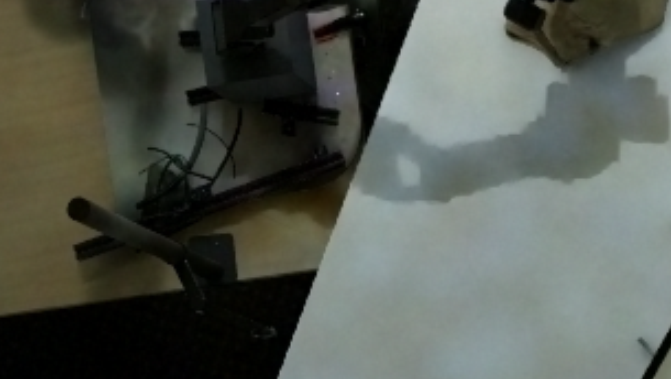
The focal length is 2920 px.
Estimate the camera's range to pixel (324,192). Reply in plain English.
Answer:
It's 478 centimeters away.
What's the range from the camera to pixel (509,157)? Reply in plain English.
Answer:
It's 451 centimeters away.
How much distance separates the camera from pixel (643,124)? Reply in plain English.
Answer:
448 centimeters, roughly.
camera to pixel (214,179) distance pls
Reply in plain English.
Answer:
Roughly 473 centimeters.
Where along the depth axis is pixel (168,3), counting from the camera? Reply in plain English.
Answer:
Maybe 485 centimeters.
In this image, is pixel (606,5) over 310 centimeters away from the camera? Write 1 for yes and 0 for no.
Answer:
1
